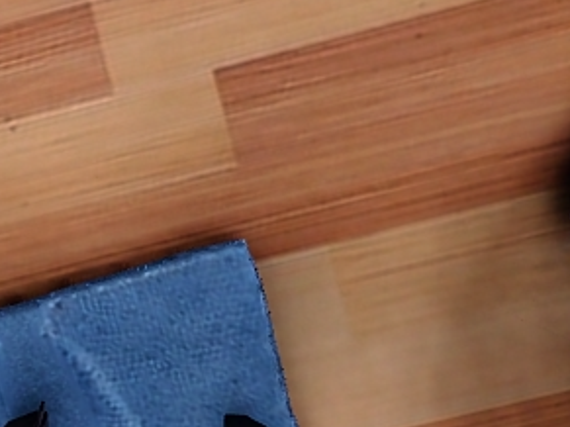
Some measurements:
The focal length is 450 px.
Query: In this picture, how far from the camera is the spot at 318,24, in millimeters?
Result: Approx. 142 millimetres
Query: Which is closer to where the photo was taken from, the spot at 175,102 or the spot at 514,30?
Result: The spot at 175,102
Query: Has the spot at 531,404 got more than 92 millimetres of space between it and the camera?
Result: Yes
Query: Say the depth of the spot at 402,210. Answer in millimeters.
Result: Approx. 160 millimetres
Query: How far away from the viewer does the spot at 533,112 sit, in millimeters?
Result: Approx. 167 millimetres
